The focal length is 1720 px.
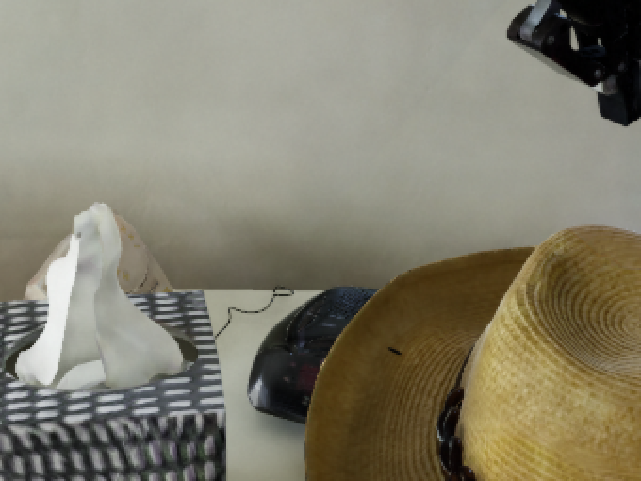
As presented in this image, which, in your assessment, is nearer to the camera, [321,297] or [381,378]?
[381,378]

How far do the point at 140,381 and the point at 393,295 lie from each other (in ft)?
0.716

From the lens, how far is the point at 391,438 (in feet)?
3.060

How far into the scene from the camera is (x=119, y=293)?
812 mm

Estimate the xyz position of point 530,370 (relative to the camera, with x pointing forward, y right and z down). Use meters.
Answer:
(0.828, 0.100, 0.062)

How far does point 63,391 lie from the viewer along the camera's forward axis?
0.804m

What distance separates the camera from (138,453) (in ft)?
2.611

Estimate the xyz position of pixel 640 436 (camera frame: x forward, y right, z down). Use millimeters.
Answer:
(813, 150, 92)

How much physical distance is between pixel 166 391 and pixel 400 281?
9.10 inches

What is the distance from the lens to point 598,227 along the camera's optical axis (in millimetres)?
918

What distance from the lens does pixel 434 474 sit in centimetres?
89.5

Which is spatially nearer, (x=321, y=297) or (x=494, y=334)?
(x=494, y=334)

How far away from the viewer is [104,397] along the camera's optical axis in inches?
31.47

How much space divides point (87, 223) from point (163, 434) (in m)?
0.106

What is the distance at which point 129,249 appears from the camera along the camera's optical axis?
108.4 cm

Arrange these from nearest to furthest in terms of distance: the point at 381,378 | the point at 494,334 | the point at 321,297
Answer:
the point at 494,334 → the point at 381,378 → the point at 321,297

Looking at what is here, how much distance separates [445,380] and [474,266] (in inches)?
3.87

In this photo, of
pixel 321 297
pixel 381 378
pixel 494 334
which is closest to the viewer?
pixel 494 334

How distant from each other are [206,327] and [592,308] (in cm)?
19.6

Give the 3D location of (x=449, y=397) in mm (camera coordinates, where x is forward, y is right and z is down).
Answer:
(905, 68, 82)

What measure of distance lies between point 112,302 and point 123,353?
2.6 cm

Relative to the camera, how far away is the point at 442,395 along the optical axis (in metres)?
0.937
